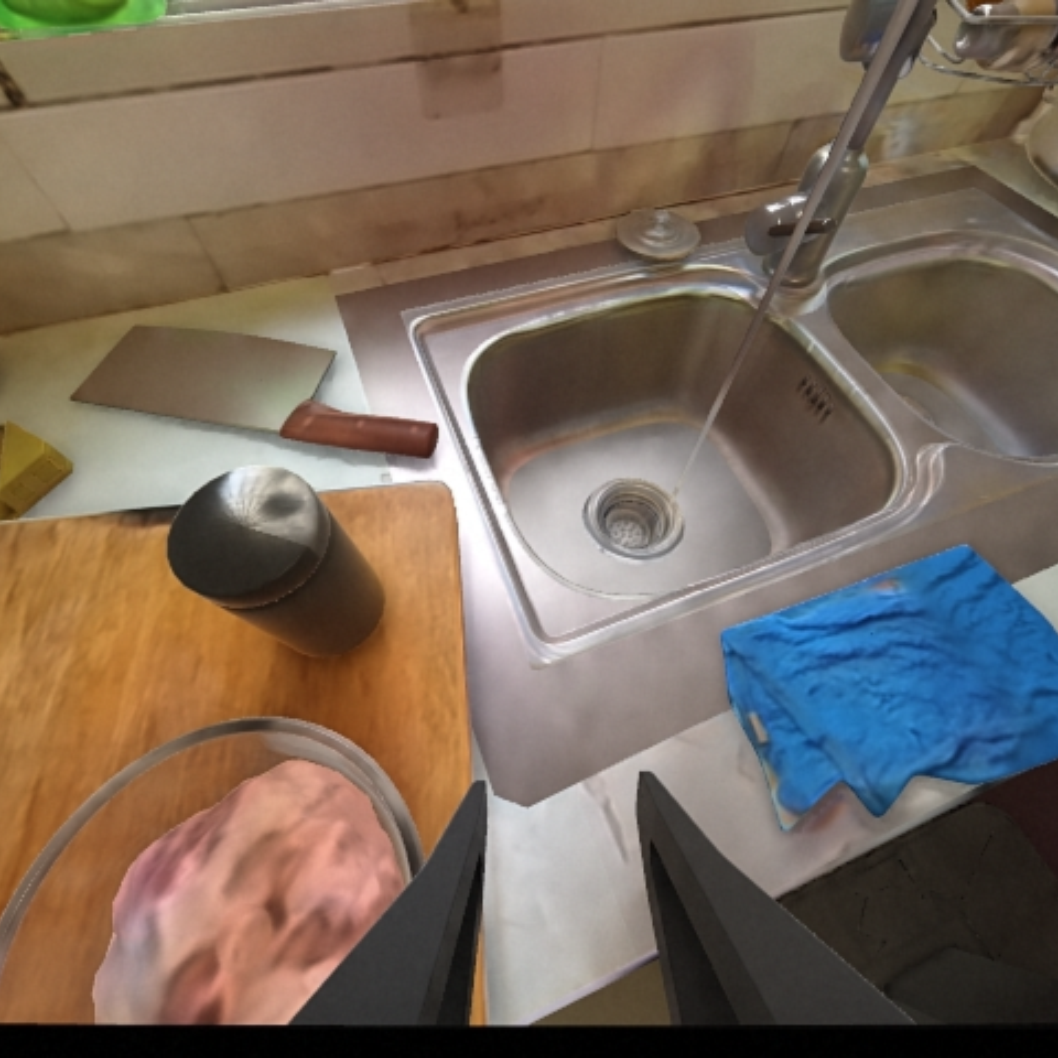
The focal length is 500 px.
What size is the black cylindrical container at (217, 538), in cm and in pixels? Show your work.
True size: about 10.9 cm
Opposite edges: (187, 500), (383, 612)
Apparent size = sqrt((383 - 187)^2 + (612 - 500)^2) = 226 px
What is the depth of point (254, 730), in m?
0.205
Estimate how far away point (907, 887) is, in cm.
70.2
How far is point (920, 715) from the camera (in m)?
0.291
